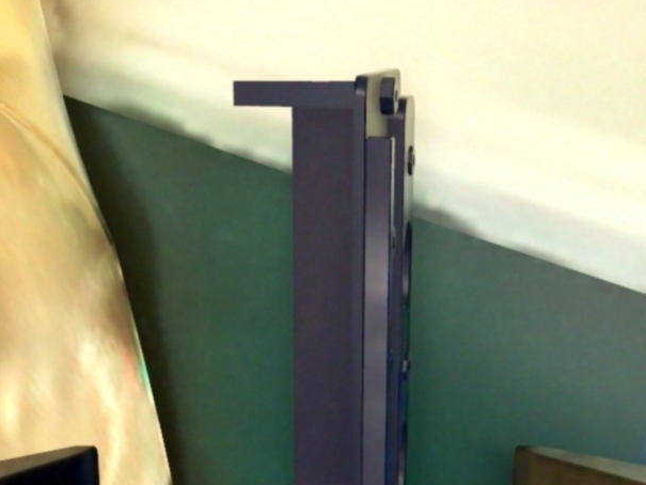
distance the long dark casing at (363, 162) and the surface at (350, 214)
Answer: 5.2 cm.
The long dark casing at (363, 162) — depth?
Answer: 17.7 cm.
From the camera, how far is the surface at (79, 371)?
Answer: 23.5 cm.
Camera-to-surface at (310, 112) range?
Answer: 22.4 cm.
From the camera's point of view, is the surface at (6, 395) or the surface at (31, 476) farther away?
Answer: The surface at (6, 395).
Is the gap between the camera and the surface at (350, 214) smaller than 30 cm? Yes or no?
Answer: Yes.
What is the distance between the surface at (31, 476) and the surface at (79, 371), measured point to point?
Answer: 10.7 cm.
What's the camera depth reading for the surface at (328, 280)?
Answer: 23.3 cm.
